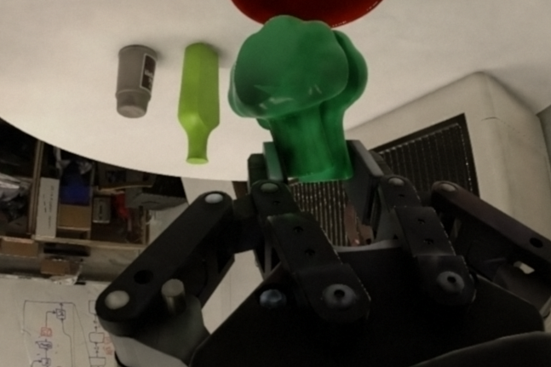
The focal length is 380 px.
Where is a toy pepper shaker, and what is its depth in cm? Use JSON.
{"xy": [137, 97], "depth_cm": 36.2}
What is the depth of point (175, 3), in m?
0.32
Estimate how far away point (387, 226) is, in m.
0.11
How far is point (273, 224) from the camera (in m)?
0.10
